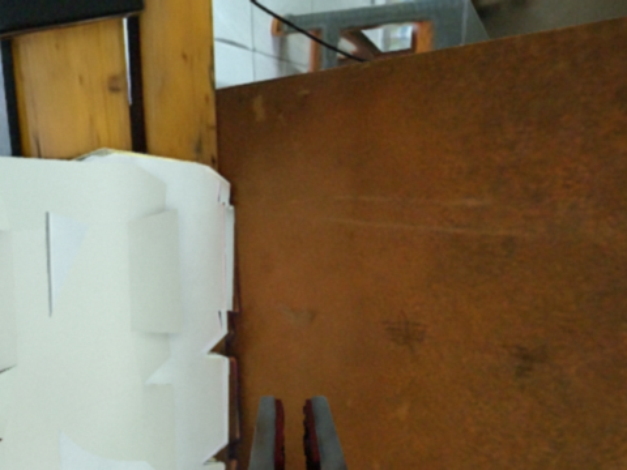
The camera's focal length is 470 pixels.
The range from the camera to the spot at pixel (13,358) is twenty-nine centimetres.
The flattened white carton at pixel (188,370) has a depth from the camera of forty-three centimetres.
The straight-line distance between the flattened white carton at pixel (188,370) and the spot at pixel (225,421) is eight centimetres.
